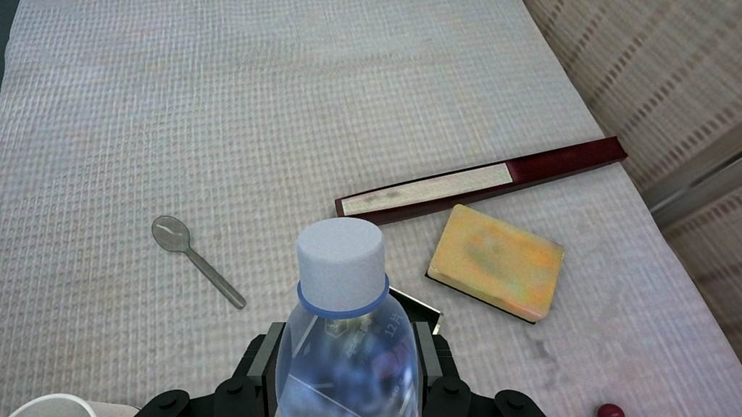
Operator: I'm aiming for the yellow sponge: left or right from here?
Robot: right
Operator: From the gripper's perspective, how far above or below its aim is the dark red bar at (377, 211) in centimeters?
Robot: up: 0.5 cm
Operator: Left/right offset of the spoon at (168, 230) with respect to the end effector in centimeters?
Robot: left: 19.8 cm
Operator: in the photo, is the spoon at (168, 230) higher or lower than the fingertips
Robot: higher
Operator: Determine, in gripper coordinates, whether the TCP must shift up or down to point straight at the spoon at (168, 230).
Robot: down
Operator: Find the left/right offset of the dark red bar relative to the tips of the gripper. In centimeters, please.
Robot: right: 1.5 cm
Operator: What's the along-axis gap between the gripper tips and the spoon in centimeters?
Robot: 22.3 cm
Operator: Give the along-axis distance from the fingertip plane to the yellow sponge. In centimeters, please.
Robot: 17.9 cm
